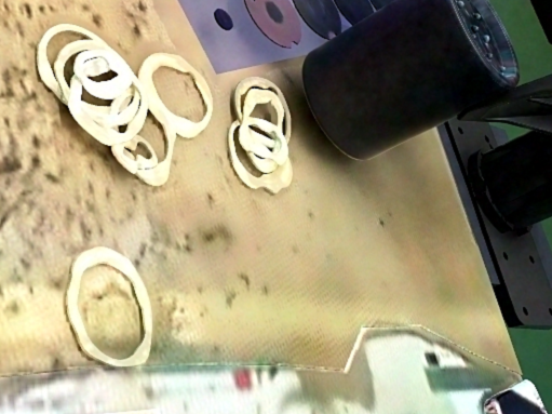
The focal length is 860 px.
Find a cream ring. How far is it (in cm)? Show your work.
Location: (183, 129)
Edge pixels: (152, 54), (206, 127)
Apparent span = √((206 - 152)² + (127 - 54)²) = 91 px
True span ≈ 4.5 cm
Distance = focal length × true span / apparent span = 860 × 4.5 / 91 = 42.5 cm
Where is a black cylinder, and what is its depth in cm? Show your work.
Location: (384, 95)
Edge pixels: (312, 112), (499, 18)
Apparent span = √((499 - 312)² + (112 - 18)²) = 209 px
True span ≈ 11.8 cm
Distance = focal length × true span / apparent span = 860 × 11.8 / 209 = 48.6 cm
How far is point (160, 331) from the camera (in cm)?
34.9
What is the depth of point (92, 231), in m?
0.347
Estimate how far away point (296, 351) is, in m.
0.402
